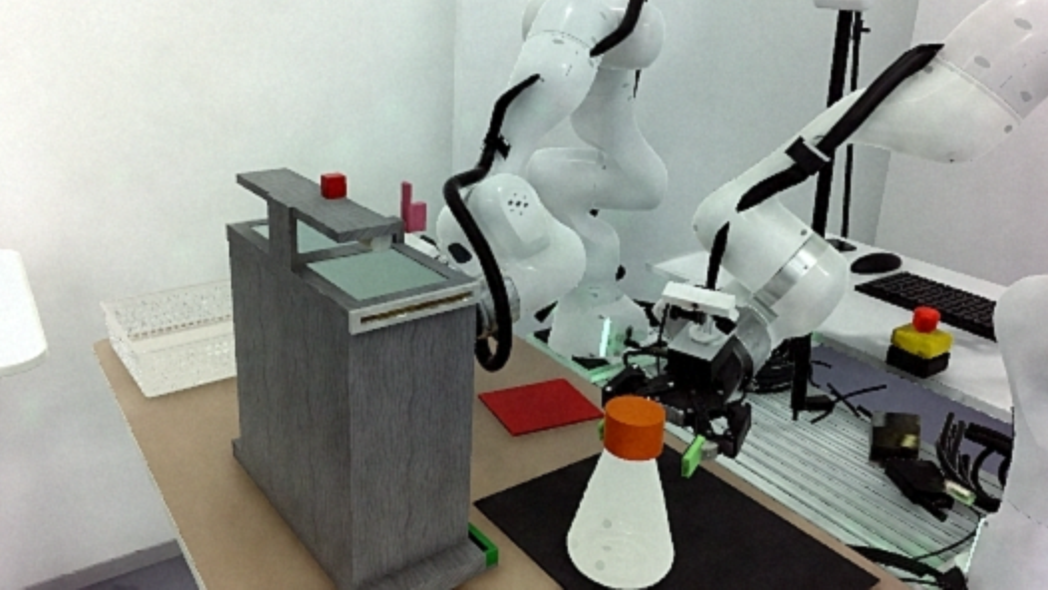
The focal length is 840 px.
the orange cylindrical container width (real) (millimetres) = 55
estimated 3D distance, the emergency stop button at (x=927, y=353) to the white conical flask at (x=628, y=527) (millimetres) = 870
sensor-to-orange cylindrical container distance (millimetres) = 792
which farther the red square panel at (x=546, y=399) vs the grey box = red square panel
